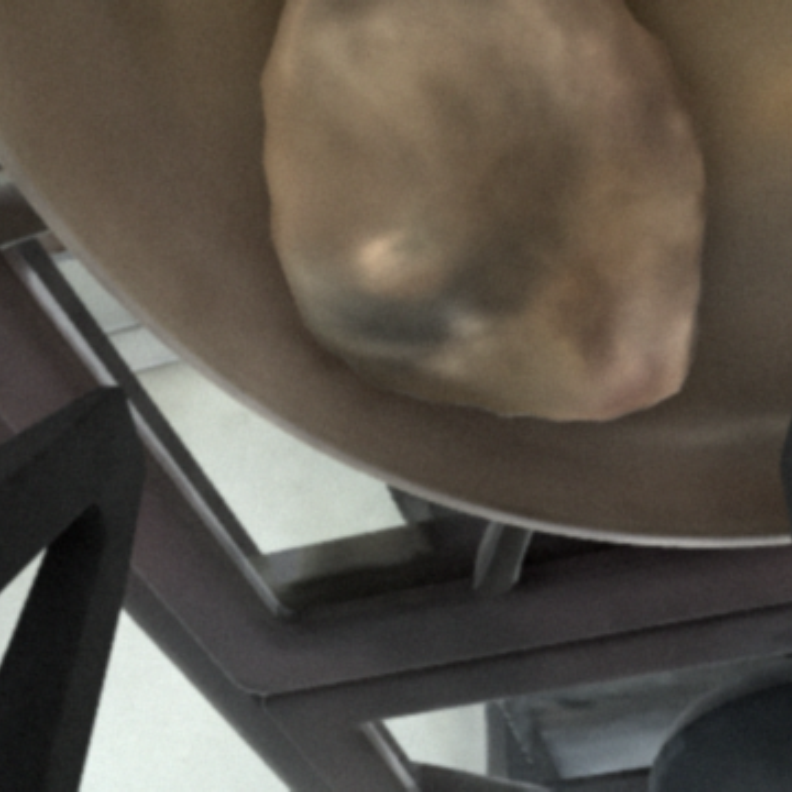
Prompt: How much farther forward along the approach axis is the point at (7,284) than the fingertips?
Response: 5.6 cm.

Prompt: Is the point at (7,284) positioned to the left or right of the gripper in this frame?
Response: Left.

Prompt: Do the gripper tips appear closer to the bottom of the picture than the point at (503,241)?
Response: Yes.

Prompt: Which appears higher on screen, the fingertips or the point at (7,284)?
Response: The point at (7,284).

